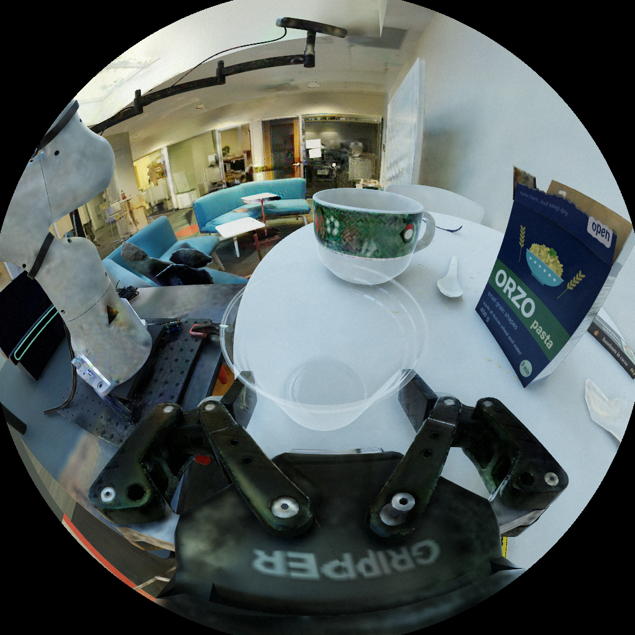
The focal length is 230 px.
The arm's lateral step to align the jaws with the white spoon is 15.6 centimetres right.
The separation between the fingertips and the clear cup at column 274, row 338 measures 4.1 centimetres.
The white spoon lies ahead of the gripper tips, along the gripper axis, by 10.8 centimetres.
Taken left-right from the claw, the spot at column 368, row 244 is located 3.9 centimetres right.
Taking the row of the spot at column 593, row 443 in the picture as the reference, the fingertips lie above it.
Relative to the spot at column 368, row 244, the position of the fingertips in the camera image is lower.
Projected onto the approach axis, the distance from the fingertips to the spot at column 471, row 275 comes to 14.8 centimetres.
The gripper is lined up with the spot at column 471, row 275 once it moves 21.5 centimetres right and 6.7 centimetres up.
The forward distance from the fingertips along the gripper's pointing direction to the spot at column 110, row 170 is 9.1 centimetres.
